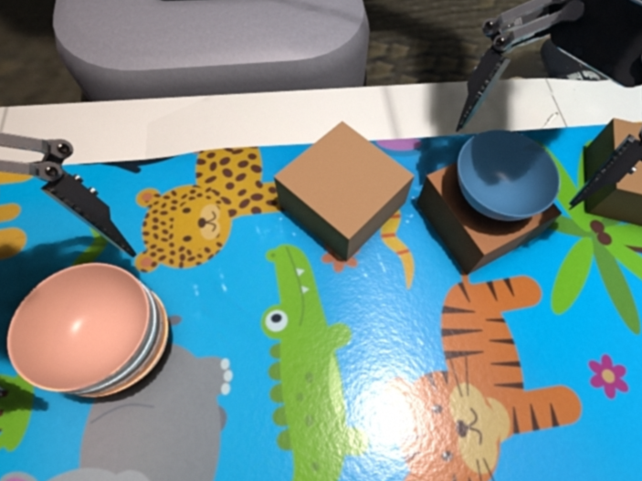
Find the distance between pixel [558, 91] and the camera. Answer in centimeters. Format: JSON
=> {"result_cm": 73.9}
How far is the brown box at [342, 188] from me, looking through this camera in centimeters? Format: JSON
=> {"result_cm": 33.0}
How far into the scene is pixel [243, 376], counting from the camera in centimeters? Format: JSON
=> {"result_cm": 31.3}
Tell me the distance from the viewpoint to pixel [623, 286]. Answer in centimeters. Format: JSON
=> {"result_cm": 33.7}
